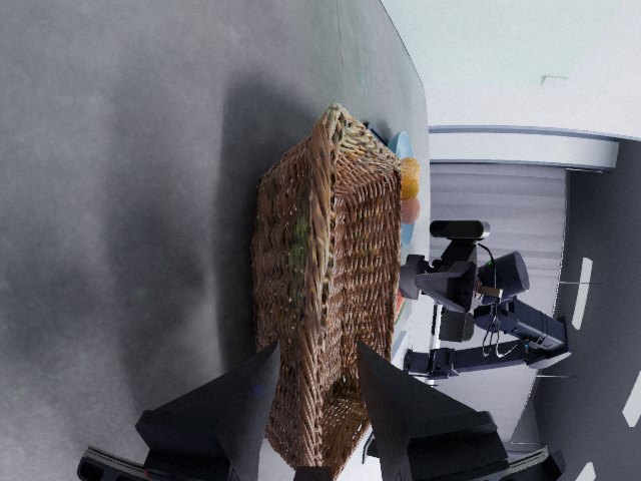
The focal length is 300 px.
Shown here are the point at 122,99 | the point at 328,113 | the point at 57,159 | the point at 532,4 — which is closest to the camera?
the point at 57,159

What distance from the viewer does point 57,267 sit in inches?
3.41

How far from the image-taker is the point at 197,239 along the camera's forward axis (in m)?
0.16

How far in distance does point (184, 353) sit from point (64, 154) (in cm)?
12.2

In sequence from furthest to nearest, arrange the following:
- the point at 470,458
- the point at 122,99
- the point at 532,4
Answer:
the point at 532,4 → the point at 122,99 → the point at 470,458

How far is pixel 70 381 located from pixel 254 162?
6.84 inches

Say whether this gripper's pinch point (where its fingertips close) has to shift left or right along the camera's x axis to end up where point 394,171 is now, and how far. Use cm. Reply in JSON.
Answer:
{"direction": "right", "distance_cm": 8.0}

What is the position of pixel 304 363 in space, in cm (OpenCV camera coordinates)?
(-0.8, 6.4, 14.4)

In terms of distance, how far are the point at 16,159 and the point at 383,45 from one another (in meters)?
0.60

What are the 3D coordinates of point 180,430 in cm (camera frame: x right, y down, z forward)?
(-3.9, 5.2, 6.3)

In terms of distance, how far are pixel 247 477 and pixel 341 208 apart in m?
0.26

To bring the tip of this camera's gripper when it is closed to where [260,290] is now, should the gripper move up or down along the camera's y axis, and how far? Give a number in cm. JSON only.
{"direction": "up", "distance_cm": 2.4}

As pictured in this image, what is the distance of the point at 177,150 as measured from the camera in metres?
0.14

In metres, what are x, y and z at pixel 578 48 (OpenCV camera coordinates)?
(0.710, -0.528, 0.463)

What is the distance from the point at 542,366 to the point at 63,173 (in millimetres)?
785

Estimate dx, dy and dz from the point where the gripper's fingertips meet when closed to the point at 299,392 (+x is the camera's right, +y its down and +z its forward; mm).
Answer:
(-9, 28, 4)

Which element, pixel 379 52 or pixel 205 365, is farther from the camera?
pixel 379 52

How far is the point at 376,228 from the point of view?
31.6 cm

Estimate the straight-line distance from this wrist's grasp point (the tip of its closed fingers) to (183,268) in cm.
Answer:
8.4

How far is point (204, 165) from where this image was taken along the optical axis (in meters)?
0.16

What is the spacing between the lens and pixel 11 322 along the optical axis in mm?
66

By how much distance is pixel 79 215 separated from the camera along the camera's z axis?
96mm

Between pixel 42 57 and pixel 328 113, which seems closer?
pixel 42 57

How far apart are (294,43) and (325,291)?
0.22 metres

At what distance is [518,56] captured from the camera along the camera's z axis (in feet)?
2.03

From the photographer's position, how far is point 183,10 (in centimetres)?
12.3
